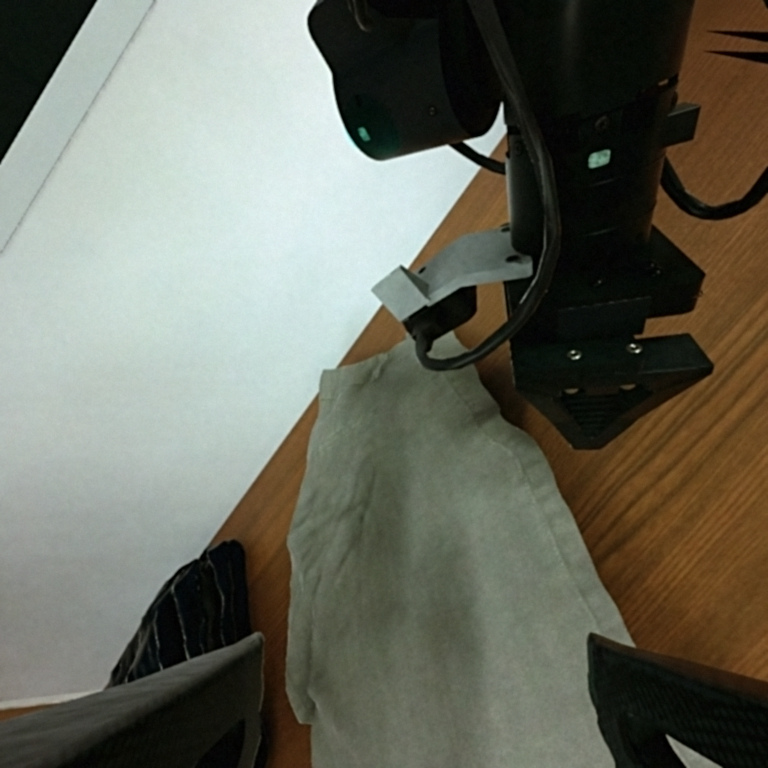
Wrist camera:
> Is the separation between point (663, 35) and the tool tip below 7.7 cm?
No.
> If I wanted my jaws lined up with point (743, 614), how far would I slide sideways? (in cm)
right by 16.9
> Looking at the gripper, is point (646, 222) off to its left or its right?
right
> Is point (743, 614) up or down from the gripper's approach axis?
down
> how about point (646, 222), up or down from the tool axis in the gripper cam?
up
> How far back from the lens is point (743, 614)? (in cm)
16.6
